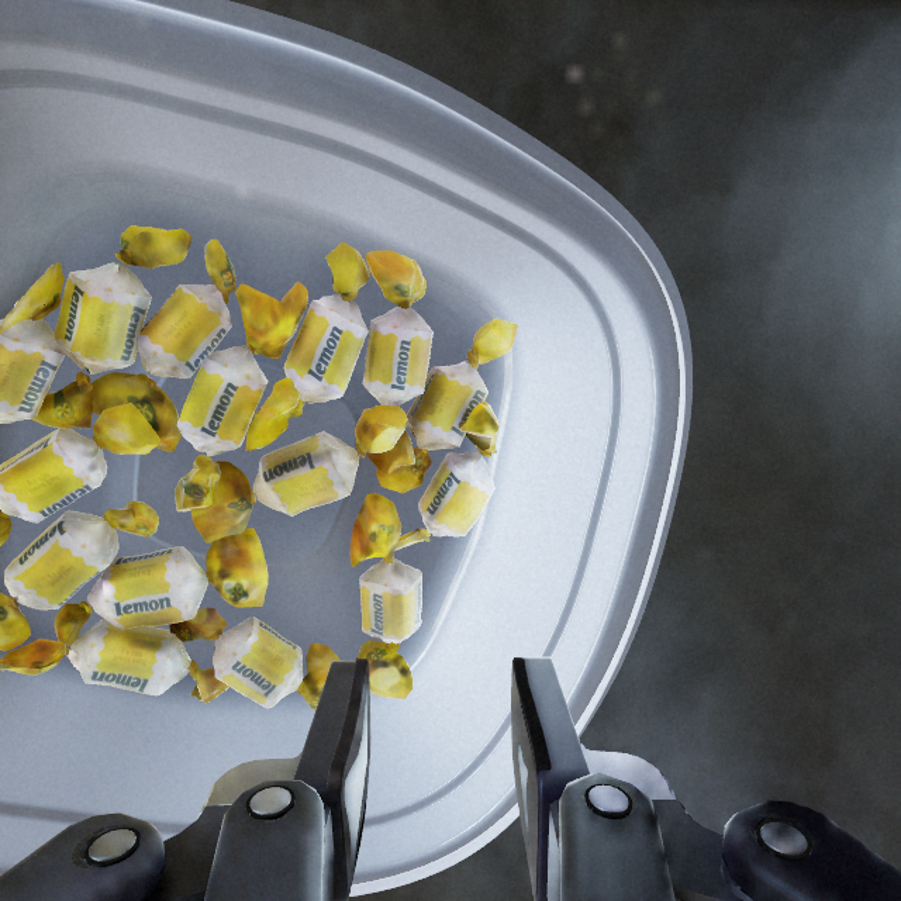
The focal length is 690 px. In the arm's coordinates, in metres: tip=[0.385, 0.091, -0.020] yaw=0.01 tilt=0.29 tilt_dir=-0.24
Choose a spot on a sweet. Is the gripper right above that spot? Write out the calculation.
Sweet: at (385, 591)
Going straight down, the gripper lands at: (384, 571)
Offset right in the image ≈ 0.000 m
Offset up in the image ≈ -0.005 m
Image right, in the arm's axes = (cos(yaw), sin(yaw)) = (cos(0.01), sin(0.01)) = (1.000, 0.010)
Image up, in the arm's axes = (-sin(yaw), cos(yaw)) = (-0.010, 1.000)
Move = offset right × image right + offset up × image up = 0.000 × (1.000, 0.010) + (-0.005) × (-0.010, 1.000) = (0.000, -0.005) m
Goal = tip + move = (0.385, 0.091) + (0.000, -0.005) = (0.385, 0.086) m
Distance to move = √(0.000² + (-0.005)²) = 0.005 m
Lined up (within 0.02 m)? 0.005 < 0.02, so yes
